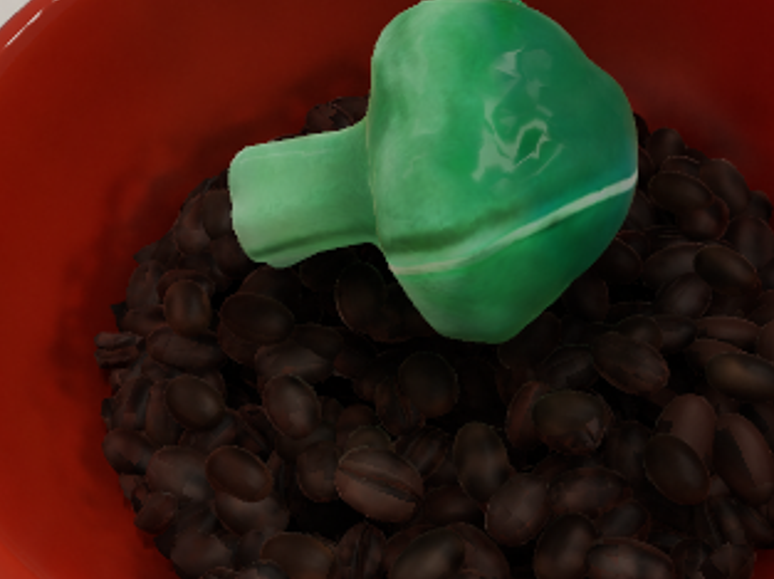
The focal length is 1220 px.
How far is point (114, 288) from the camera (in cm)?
21.4
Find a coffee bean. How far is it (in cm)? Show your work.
Location: (666, 194)
Opposite edges: (650, 178), (707, 207)
Size in the image = √((707 - 650)² + (207 - 178)²) = 64 px
Real size ≈ 1.1 cm
Distance = focal length · real size / size in the image = 1220 · 1.1 / 64 = 21.0 cm
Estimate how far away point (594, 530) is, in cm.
16.7
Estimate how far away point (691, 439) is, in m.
0.17
